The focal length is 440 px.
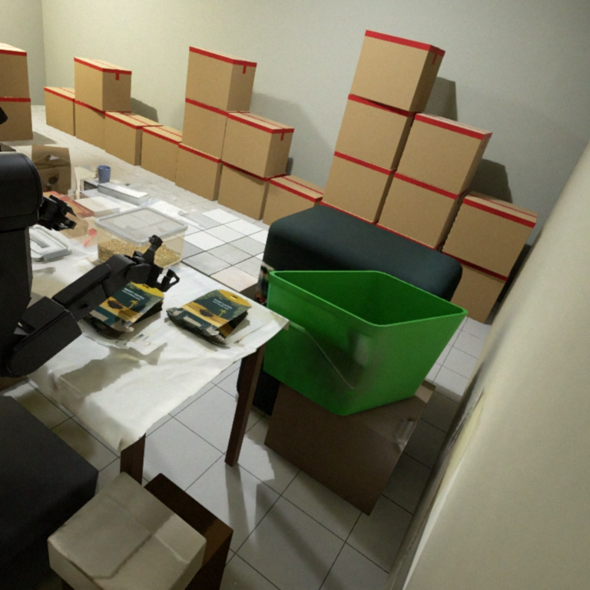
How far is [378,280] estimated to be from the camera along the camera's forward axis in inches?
70.72

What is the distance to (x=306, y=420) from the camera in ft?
5.906

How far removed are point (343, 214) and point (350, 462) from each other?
1338mm

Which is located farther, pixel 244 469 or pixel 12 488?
pixel 244 469

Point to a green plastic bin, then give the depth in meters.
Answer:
(379, 348), 1.491 meters

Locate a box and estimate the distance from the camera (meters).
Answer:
(155,555), 0.987 meters

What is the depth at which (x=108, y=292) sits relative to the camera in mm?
1121

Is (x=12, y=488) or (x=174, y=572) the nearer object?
(x=174, y=572)

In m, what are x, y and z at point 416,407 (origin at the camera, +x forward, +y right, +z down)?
(1.800, 0.500, 0.462)

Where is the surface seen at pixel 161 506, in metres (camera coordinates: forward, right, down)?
(1.087, -0.330, 0.525)

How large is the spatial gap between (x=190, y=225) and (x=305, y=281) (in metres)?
1.603

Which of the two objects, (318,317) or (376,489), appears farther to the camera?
(376,489)

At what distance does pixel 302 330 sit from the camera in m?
1.582

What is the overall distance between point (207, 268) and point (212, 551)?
165.9cm

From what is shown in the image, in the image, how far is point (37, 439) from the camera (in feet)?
4.866

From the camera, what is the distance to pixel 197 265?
2.550 meters

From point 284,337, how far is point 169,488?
64.1 centimetres

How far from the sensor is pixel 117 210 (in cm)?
285.3

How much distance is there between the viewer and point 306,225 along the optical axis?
2195 millimetres
